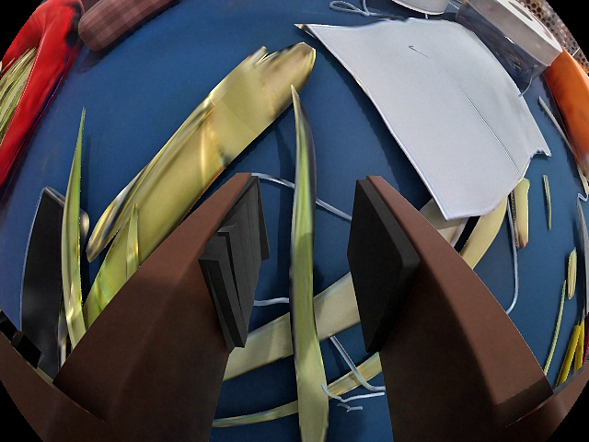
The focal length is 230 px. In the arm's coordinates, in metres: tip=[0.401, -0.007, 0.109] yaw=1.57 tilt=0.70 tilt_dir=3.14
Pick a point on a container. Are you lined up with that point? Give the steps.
Container: at (462, 21)
Going straight down, the gripper lands at: (306, 228)
Gap right in the picture ~ 0.157 m
Gap up in the picture ~ 0.210 m
Picture right, in the arm's axes = (cos(yaw), sin(yaw)) = (cos(1.57), sin(1.57)) = (0.001, 1.000)
Picture up, in the arm's axes = (-sin(yaw), cos(yaw)) = (-1.000, 0.001)
Move = gap right * picture right + gap up * picture up = 0.157 * (0.001, 1.000) + 0.210 * (-1.000, 0.001) = (-0.210, 0.157) m
Goal = tip + move = (0.401, -0.007) + (-0.210, 0.157) = (0.191, 0.150) m
Length of the move = sqrt((-0.210)**2 + 0.157**2) = 0.262 m
Lined up (within 0.02 m)? 0.262 >= 0.02, so no
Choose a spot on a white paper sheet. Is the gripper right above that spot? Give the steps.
White paper sheet: at (490, 140)
Going straight down, the gripper lands at: (306, 228)
Gap right in the picture ~ 0.111 m
Gap up in the picture ~ 0.055 m
Picture right, in the arm's axes = (cos(yaw), sin(yaw)) = (cos(1.57), sin(1.57)) = (0.001, 1.000)
Picture up, in the arm's axes = (-sin(yaw), cos(yaw)) = (-1.000, 0.001)
Move = gap right * picture right + gap up * picture up = 0.111 * (0.001, 1.000) + 0.055 * (-1.000, 0.001) = (-0.055, 0.111) m
Goal = tip + move = (0.401, -0.007) + (-0.055, 0.111) = (0.346, 0.104) m
Length of the move = sqrt((-0.055)**2 + 0.111**2) = 0.124 m
Lined up (within 0.02 m)? 0.124 >= 0.02, so no
